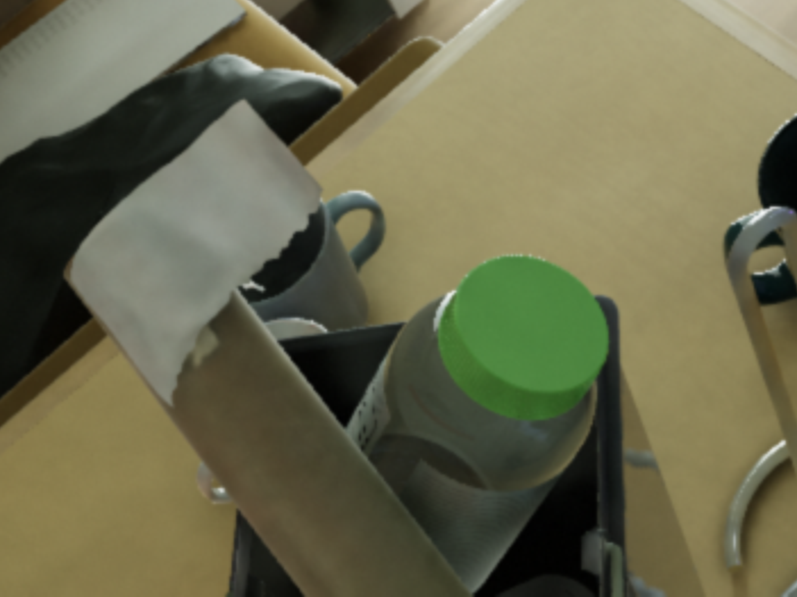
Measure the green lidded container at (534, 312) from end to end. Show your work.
Physical size ≈ 5.8 cm
Endpoints: (454, 291), (591, 383)
Size in the image = √((591 − 454)² + (383 − 291)²) = 165 px
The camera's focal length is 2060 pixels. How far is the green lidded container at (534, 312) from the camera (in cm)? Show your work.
Depth = focal length × physical size / size in the image = 2060 × 5.8 / 165 = 72.4 cm
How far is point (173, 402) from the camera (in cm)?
74.4
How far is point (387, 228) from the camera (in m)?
1.286
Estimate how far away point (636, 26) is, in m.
1.340
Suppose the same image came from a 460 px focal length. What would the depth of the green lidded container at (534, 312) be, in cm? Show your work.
Depth = focal length × physical size / size in the image = 460 × 5.8 / 165 = 16.2 cm
